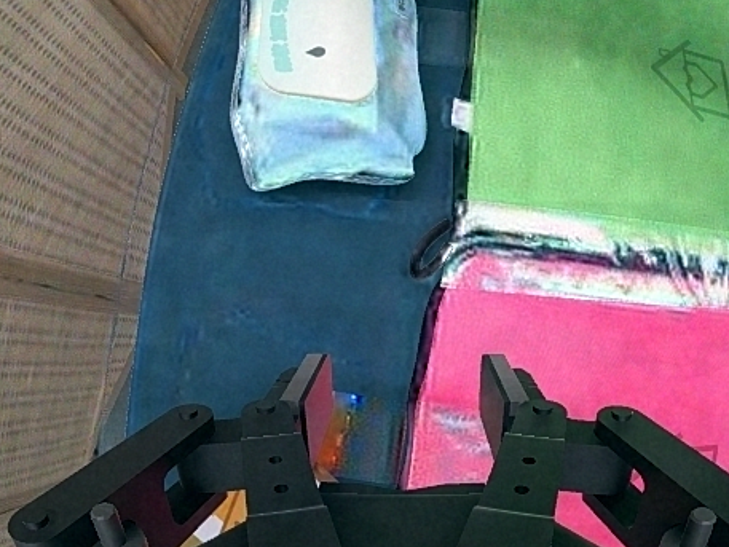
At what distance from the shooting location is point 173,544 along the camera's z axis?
8.9cm

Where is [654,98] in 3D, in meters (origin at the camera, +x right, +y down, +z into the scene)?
(0.213, -0.129, 0.293)

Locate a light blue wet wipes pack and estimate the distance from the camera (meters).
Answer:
[321,74], 0.261 meters

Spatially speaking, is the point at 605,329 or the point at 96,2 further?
the point at 96,2

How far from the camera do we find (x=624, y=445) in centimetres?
8.7

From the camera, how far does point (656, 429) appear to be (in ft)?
0.292

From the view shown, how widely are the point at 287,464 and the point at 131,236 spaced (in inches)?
37.44

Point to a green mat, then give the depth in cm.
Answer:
(629,128), 29.2 cm

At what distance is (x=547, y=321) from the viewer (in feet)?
0.921

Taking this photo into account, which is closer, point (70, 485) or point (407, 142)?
point (70, 485)

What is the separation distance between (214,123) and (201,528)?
10.79 inches

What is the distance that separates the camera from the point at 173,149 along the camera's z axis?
12.93 inches

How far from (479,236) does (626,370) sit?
12.9cm

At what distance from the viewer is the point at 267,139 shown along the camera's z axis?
266 millimetres

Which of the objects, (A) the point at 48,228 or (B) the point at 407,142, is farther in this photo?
(A) the point at 48,228

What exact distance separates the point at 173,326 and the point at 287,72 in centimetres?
18.0

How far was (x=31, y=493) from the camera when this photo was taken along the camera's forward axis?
31.34 inches

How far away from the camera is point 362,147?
26.6 centimetres

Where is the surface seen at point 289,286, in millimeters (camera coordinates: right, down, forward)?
(-48, 8, 304)
